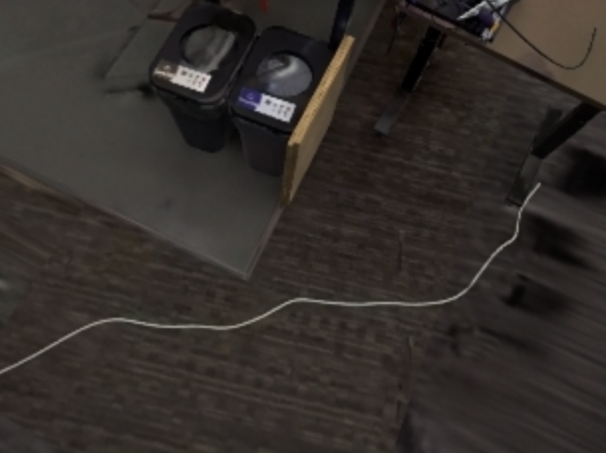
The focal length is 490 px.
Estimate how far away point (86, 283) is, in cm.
194.6
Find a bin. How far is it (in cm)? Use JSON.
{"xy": [201, 128], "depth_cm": 195.8}
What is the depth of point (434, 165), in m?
2.233
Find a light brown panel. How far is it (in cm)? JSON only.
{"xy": [293, 153], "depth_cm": 164.6}
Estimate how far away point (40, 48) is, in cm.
237.2
